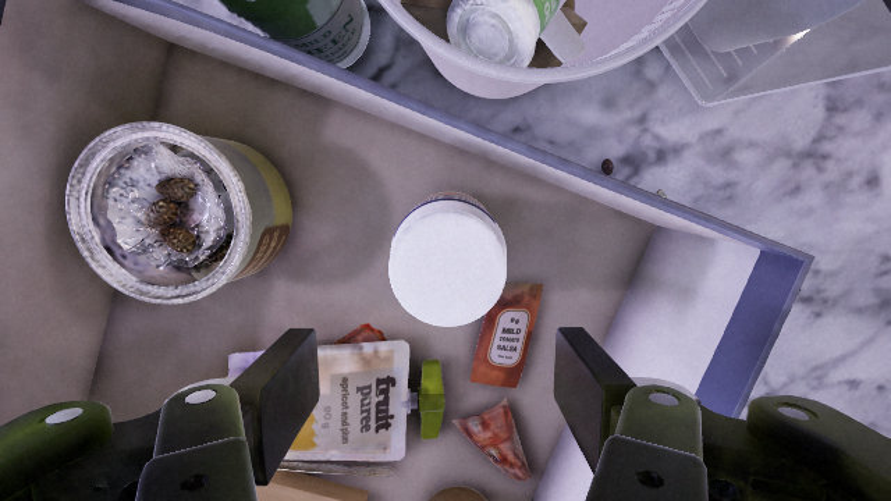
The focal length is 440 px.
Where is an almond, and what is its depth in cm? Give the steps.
Location: (185, 242)
Edges: (161, 240), (196, 240)
Span in pixels = 196 − 161 = 35 px
Actual span ≈ 1.8 cm
Distance from the camera = focal length × actual span ÷ span in pixels = 440 × 1.8 ÷ 35 = 22.6 cm
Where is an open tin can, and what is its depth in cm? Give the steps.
Location: (234, 247)
Edges: (152, 303), (197, 135)
Span in pixels = √((197 − 152)² + (303 − 135)²) = 174 px
Actual span ≈ 8.5 cm
Distance from the camera = focal length × actual span ÷ span in pixels = 440 × 8.5 ÷ 174 = 21.5 cm
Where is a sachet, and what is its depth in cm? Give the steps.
Location: (501, 366)
Edges: (493, 385), (518, 282)
Span in pixels = √((518 − 493)² + (385 − 282)²) = 106 px
Actual span ≈ 6.7 cm
Distance from the camera = focal length × actual span ÷ span in pixels = 440 × 6.7 ÷ 106 = 27.8 cm
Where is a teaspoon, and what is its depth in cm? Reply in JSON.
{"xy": [365, 471], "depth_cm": 29.1}
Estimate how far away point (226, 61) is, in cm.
25.2
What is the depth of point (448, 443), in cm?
29.1
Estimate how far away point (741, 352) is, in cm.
16.5
